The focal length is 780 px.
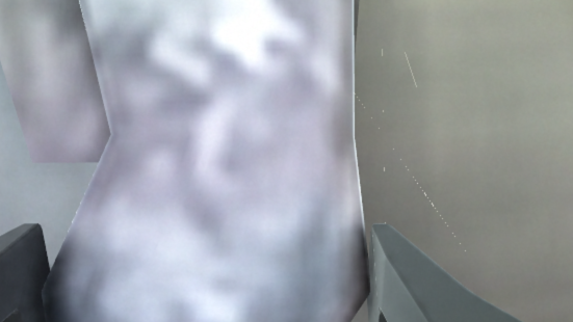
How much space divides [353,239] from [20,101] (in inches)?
2.37

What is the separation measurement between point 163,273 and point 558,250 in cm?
10.3

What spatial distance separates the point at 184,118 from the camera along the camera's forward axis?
0.388 ft

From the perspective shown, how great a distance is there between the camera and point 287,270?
0.118 m

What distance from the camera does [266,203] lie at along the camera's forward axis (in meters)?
0.118

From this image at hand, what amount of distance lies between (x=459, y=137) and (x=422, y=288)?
9.1 centimetres

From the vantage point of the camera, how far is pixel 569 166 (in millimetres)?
178

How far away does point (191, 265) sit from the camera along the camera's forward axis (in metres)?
0.117

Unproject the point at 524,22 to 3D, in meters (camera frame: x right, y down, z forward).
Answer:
(0.053, -0.031, 0.175)

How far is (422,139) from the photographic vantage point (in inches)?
7.00

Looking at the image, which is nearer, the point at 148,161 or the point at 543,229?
the point at 148,161

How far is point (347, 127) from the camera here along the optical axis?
4.81 inches

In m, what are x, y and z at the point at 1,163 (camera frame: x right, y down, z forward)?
(-0.065, 0.001, 0.178)

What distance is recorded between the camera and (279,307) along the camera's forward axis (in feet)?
0.386

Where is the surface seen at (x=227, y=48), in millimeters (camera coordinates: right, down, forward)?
(-9, -17, 118)

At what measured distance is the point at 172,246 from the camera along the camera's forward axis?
0.386ft

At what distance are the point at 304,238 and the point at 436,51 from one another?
0.075m

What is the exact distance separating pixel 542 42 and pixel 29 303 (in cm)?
12.2

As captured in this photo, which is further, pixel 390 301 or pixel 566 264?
pixel 566 264

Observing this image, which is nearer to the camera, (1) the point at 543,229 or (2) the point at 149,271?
(2) the point at 149,271

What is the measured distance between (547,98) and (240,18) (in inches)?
3.48
